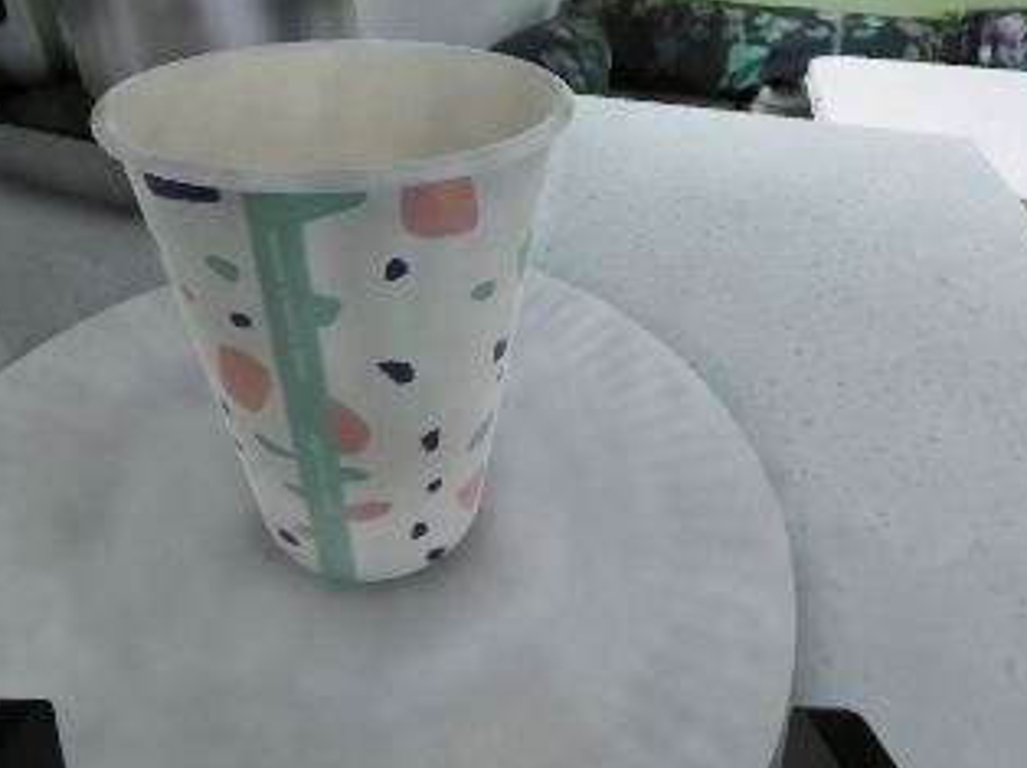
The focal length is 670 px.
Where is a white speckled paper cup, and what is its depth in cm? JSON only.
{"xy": [318, 357], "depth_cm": 11.5}
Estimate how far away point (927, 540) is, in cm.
17.6
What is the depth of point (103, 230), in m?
0.33
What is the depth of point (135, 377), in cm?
21.7
